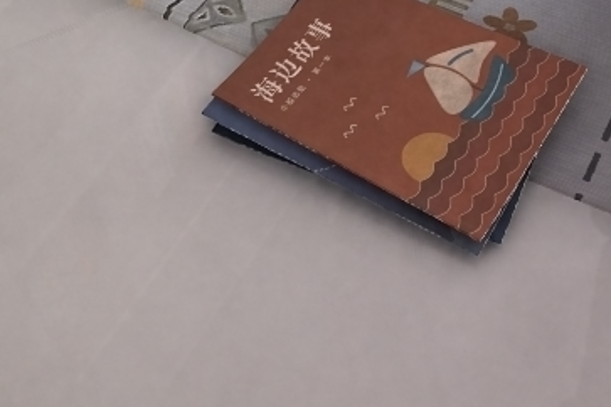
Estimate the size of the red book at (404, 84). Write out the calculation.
True size ~ 22.4 cm
Endpoints: (283, 18), (535, 155)
Size in the image = sqrt((535 - 283)**2 + (155 - 18)**2) = 287 px
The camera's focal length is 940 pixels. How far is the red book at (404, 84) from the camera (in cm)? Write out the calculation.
Distance from the camera = focal length * true size / size in the image = 940 * 22.4 / 287 = 73.4 cm
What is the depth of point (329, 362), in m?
0.597
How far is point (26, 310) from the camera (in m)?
0.630
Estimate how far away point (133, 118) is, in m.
0.725
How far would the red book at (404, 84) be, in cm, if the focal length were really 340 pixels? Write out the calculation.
Distance from the camera = focal length * true size / size in the image = 340 * 22.4 / 287 = 26.5 cm
